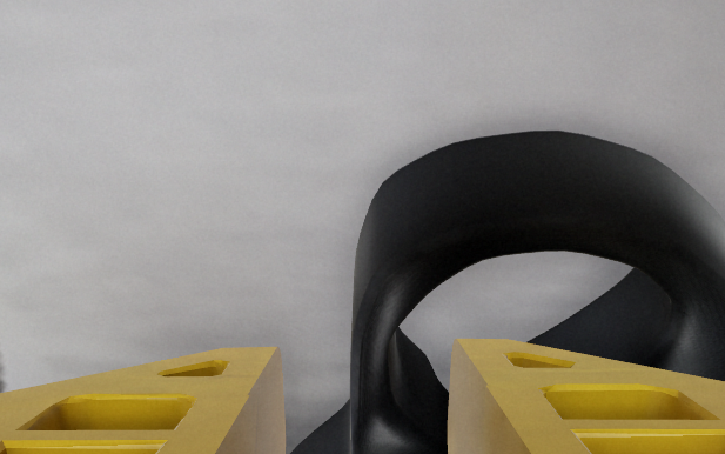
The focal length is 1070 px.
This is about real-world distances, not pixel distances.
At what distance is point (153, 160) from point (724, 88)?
54 millimetres

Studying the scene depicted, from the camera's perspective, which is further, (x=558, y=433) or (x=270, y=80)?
(x=270, y=80)

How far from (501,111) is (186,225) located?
35 millimetres

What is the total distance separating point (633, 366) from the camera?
0.09 m

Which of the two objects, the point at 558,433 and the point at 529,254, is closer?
the point at 558,433

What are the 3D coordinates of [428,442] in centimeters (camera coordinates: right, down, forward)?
(0.7, 2.4, 11.7)

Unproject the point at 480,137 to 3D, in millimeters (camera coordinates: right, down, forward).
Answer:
(11, -9, 102)

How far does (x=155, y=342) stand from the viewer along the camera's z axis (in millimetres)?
125

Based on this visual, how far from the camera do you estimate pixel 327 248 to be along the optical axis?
113mm

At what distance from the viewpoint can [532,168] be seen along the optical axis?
0.10 meters

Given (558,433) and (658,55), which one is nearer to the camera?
(558,433)

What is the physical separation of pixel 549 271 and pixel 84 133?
0.166ft

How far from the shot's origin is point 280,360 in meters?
0.11

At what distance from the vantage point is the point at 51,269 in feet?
0.38

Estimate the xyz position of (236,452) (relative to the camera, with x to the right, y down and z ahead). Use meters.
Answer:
(-0.009, 0.017, 0.079)

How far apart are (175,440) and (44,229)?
45 mm

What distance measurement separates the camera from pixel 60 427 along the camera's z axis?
3.33 inches

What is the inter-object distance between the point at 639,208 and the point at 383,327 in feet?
0.09

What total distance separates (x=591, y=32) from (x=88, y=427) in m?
0.05

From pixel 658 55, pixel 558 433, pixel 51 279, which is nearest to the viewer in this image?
pixel 558 433

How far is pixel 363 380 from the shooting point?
10.8 cm

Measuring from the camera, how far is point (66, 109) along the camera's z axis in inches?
3.95

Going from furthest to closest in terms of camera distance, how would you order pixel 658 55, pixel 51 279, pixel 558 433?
pixel 51 279
pixel 658 55
pixel 558 433
